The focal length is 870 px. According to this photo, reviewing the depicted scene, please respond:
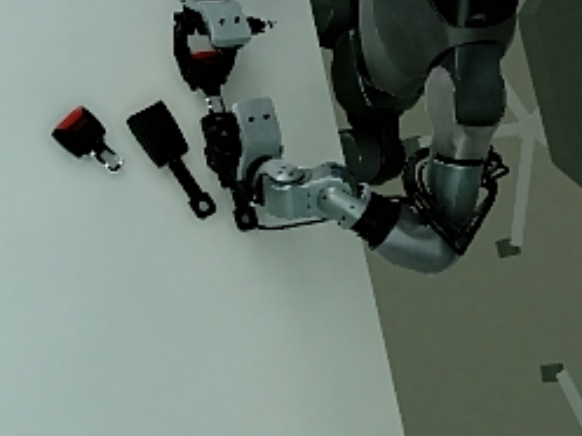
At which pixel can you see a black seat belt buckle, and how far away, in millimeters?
[153,137], 1116 millimeters

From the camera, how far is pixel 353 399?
1.172 meters

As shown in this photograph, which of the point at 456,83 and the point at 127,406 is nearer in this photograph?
the point at 456,83

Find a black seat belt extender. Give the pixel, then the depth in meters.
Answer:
(80, 134), 1.084 meters

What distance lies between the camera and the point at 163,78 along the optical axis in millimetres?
1171

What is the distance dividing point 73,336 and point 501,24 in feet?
2.015

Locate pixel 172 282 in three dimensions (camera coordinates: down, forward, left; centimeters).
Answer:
(8.2, 111.7, 14.9)

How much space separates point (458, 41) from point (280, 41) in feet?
1.169

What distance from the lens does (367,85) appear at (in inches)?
50.97

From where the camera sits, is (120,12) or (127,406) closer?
(127,406)

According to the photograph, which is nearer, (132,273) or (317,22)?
(132,273)

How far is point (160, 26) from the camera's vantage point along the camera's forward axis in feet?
3.889

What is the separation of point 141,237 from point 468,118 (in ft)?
1.424

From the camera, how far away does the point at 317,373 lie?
1161 mm

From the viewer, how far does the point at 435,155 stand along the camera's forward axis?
0.996 m

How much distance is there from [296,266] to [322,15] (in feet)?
1.353

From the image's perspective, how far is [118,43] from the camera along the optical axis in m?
1.159

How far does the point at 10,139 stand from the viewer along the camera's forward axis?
3.556 feet

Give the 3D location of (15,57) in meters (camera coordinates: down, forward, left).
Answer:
(-0.196, 1.107, 0.336)
